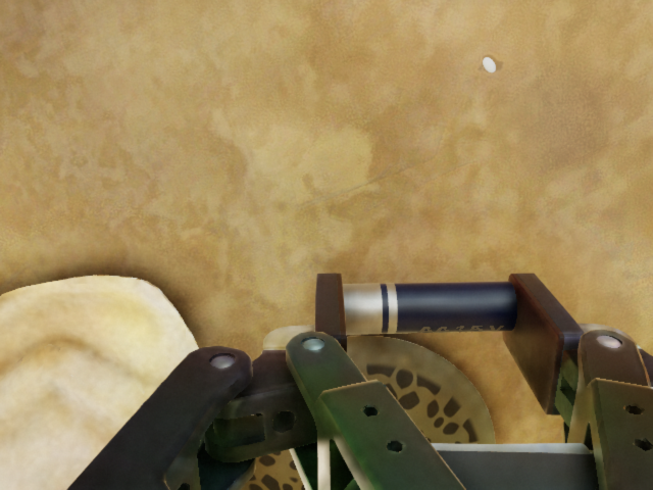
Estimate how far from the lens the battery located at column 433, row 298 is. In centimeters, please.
16.1 cm.
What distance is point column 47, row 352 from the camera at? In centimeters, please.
19.0 cm.
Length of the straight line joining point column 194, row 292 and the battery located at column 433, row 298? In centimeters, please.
8.2 cm.
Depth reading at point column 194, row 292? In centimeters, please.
19.7 cm.
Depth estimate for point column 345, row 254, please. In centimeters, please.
19.5 cm.
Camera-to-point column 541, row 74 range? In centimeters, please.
18.1 cm.
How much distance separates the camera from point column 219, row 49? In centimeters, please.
17.7 cm.
